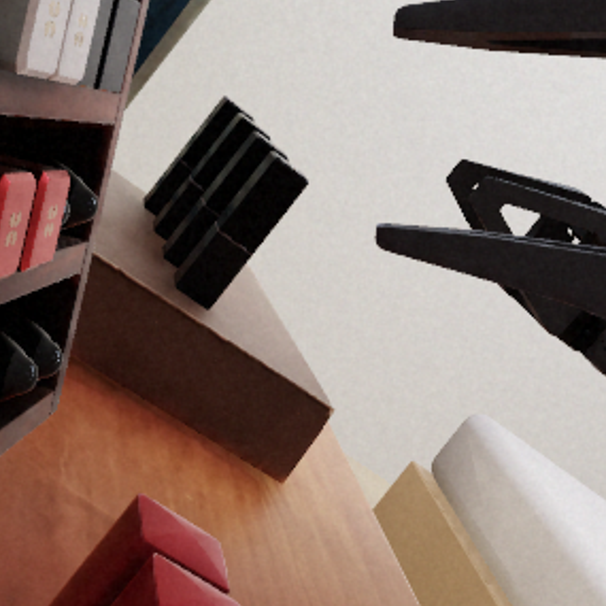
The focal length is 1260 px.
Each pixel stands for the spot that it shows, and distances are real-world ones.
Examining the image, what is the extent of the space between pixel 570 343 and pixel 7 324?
15.02 inches

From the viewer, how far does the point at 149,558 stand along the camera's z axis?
23.9 centimetres

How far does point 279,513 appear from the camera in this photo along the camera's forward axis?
575 mm

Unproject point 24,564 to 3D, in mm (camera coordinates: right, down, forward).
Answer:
(-80, 75, 377)

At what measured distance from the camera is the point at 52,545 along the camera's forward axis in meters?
0.40

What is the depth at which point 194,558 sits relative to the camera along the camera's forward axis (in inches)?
9.74

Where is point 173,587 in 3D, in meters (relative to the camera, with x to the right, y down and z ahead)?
(-0.023, 0.050, 0.229)

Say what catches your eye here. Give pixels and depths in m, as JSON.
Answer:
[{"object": "flat brown box", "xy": [154, 373], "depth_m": 0.579}]

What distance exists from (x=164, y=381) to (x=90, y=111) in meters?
0.30

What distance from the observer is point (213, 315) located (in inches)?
23.94

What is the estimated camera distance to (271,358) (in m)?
0.61

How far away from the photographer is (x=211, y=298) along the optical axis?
60.5 centimetres

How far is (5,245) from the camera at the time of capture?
23.1cm
